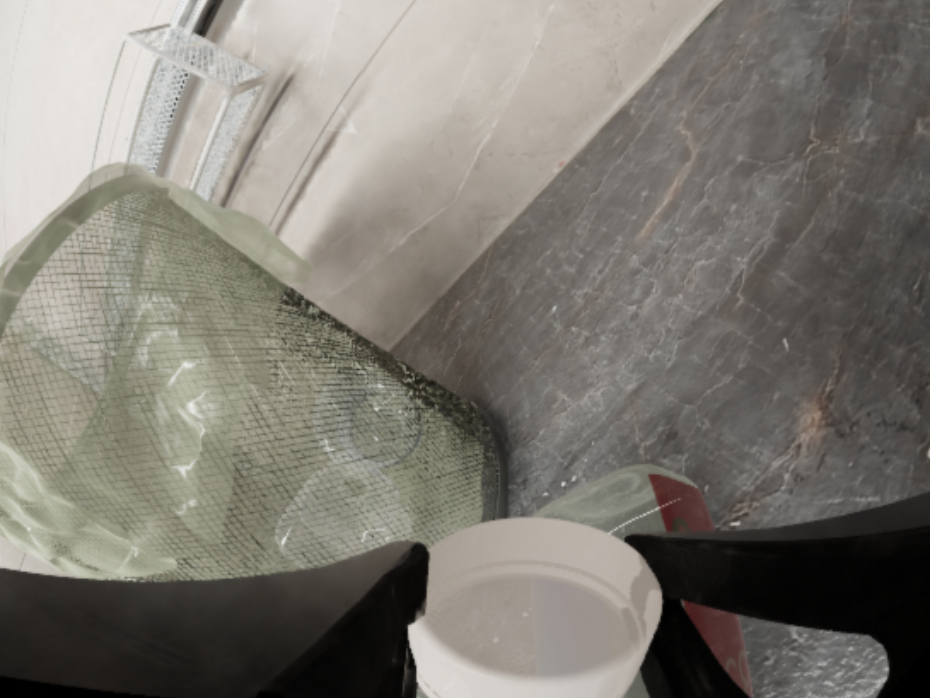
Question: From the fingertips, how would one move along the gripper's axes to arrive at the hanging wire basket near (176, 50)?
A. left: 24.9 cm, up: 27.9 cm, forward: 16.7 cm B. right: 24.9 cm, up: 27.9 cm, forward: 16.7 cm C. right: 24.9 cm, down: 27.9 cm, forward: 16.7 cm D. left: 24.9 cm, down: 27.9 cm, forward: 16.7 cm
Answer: A

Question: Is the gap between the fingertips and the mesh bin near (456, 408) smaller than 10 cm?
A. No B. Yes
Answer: A

